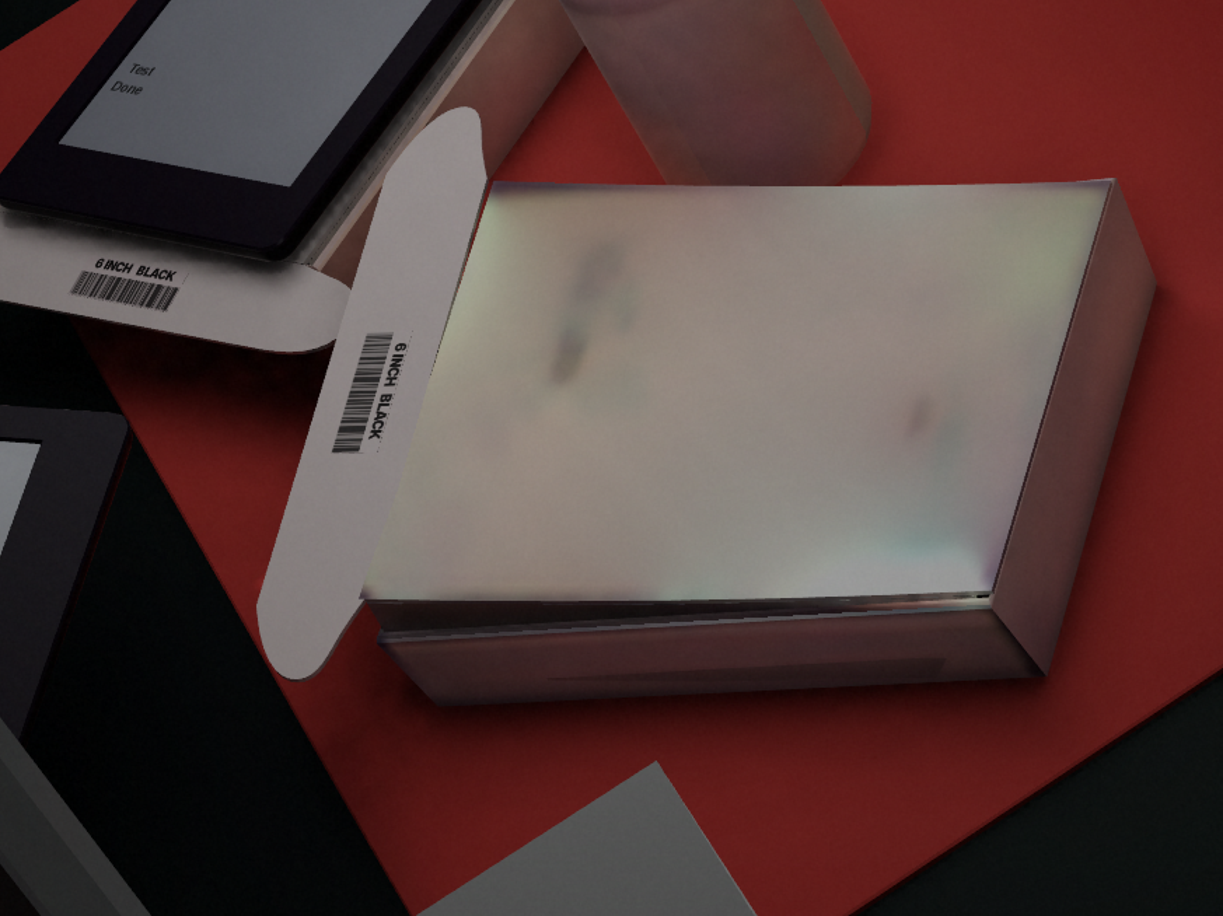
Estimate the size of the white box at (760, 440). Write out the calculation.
Real size ≈ 20.3 cm
Edge pixels: (320, 392), (1102, 478)
Size in the image = √((1102 - 320)² + (478 - 392)²) = 787 px
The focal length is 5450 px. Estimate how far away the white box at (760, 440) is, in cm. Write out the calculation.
Depth = focal length × real size / size in the image = 5450 × 20.3 / 787 = 140.6 cm
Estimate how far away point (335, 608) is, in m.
1.333
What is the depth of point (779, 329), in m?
1.342
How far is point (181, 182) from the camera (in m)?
1.487
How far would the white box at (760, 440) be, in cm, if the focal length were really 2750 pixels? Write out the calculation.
Depth = focal length × real size / size in the image = 2750 × 20.3 / 787 = 70.9 cm
